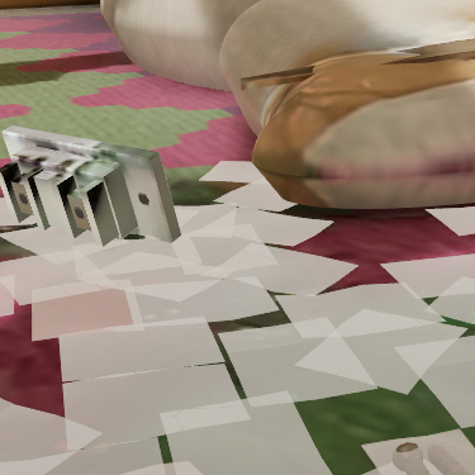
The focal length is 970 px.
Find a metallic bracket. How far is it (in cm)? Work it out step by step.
Pixel: (48, 166)
Endpoints: (82, 232), (99, 142)
Size in the image = sqrt((99 - 82)**2 + (232 - 142)**2) = 92 px
True size ~ 2.3 cm
Depth = focal length * true size / size in the image = 970 * 2.3 / 92 = 24.2 cm
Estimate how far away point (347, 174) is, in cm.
24.4
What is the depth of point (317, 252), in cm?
22.4
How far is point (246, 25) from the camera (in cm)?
34.2
